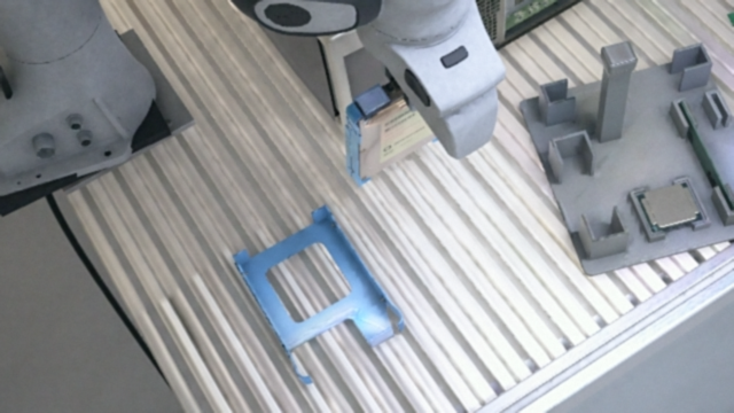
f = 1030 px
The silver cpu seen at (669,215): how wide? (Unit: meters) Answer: 0.052 metres.
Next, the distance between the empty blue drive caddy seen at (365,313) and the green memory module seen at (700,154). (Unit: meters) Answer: 0.379 metres.
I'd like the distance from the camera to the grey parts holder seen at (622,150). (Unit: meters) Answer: 1.076 metres.
